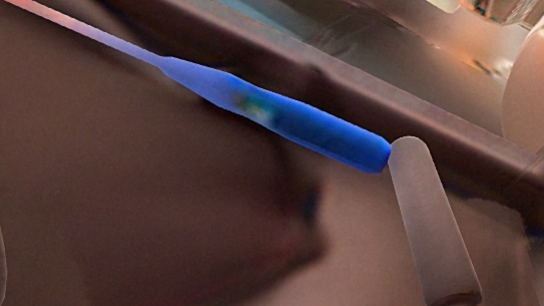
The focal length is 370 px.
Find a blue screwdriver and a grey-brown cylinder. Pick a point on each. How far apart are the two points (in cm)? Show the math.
Blue screwdriver: pixel (264, 106), depth ~ 27.1 cm
Grey-brown cylinder: pixel (449, 254), depth ~ 21.9 cm
Difference across the image ~ 15.4 cm
Depth difference = 27.1 - 21.9 = 5.2 cm
Distance = sqrt(difference across the image**2 + depth difference**2) = sqrt(15.4**2 + 5.2**2) = 16.3 cm
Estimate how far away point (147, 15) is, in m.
0.33
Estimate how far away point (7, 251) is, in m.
0.17
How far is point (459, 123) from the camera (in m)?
0.32
